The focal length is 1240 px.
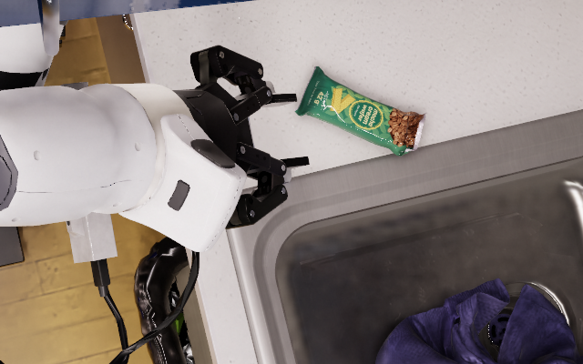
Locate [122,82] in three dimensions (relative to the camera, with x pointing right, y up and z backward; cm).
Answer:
(-24.9, 14.7, -182.7)

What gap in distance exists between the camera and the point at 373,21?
1.295 meters

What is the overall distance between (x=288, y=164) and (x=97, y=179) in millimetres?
249

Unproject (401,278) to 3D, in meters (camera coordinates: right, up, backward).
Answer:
(0.124, -0.110, -1.404)

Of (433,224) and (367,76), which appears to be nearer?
(367,76)

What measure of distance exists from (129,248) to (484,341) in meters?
0.827

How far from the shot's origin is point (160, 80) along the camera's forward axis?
124.5 cm

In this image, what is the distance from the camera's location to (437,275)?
4.636 feet

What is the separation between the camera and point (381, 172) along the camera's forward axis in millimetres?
1274

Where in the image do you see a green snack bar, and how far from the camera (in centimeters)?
[403,135], 126.7 centimeters

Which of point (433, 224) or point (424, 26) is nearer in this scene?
point (424, 26)

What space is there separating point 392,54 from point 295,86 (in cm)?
11.0

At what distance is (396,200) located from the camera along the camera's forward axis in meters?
1.284

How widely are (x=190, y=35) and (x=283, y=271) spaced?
291 millimetres

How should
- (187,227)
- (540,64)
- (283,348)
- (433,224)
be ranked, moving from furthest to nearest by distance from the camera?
(433,224), (540,64), (283,348), (187,227)

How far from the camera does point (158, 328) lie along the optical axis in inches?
35.50

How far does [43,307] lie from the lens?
2.045m

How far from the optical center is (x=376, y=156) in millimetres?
1281
